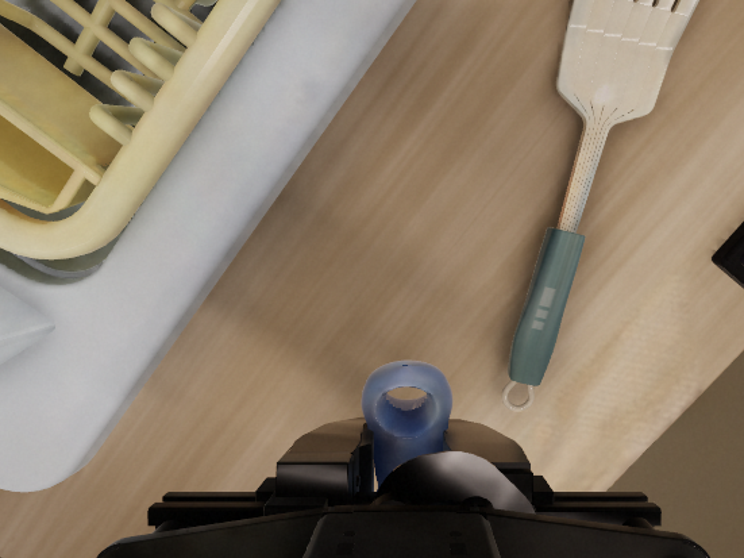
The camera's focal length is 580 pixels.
[INFO] finger-to-spatula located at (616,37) gap: 15.6 centimeters
